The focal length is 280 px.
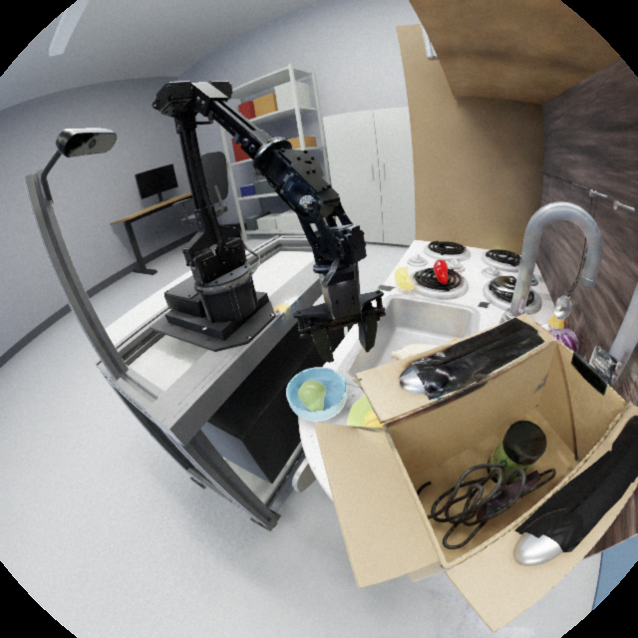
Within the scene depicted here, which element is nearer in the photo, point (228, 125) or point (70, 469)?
point (228, 125)

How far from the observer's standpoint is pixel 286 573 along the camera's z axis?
51.1 centimetres

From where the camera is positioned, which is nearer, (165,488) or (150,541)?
(150,541)

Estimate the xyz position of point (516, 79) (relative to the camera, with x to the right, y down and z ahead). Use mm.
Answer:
(370, -448, 276)

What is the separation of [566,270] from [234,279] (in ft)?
1.994

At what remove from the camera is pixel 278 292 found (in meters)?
0.544

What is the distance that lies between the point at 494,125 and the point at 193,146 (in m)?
0.719

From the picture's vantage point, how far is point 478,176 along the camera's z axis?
604 millimetres

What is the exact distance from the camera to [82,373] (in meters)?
1.347

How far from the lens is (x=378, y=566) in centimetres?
8.6

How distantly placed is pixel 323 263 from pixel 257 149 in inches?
5.58

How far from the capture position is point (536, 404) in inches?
10.12

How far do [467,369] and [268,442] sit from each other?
465 mm

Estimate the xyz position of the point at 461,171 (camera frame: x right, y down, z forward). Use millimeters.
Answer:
(396, -410, 622)

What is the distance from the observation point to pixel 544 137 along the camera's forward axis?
0.430 m

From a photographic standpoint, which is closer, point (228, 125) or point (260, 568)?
point (228, 125)

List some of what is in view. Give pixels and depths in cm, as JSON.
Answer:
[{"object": "tap spout", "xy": [591, 266], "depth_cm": 20.4}]

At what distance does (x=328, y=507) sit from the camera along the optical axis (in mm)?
677
